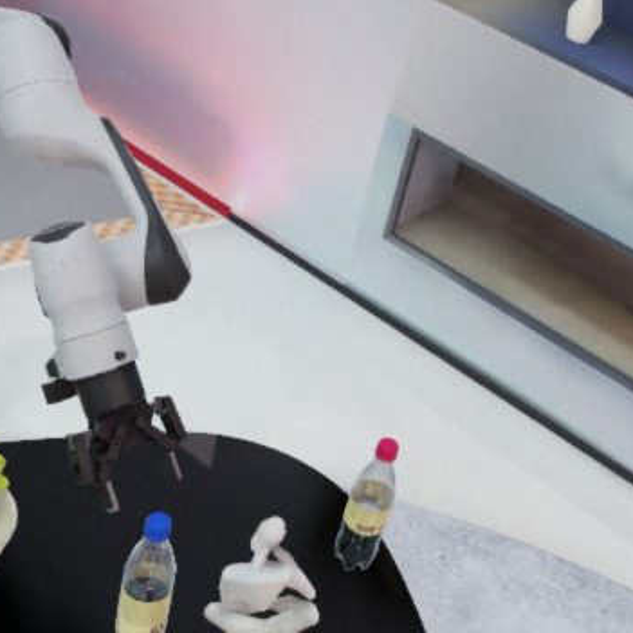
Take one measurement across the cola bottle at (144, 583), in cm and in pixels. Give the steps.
Actual span ≈ 6.1 cm
Endpoints: (123, 580), (172, 588)
Apparent span = √((172 - 123)² + (588 - 580)²) = 50 px
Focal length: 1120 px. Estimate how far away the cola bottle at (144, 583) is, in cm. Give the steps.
Distance = focal length · actual span / apparent span = 1120 · 6.1 / 50 = 136.6 cm
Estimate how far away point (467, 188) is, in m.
2.918
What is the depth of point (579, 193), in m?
2.397
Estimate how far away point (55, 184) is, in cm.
300.6
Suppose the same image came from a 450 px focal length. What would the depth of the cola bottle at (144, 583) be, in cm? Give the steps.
Distance = focal length · actual span / apparent span = 450 · 6.1 / 50 = 54.9 cm
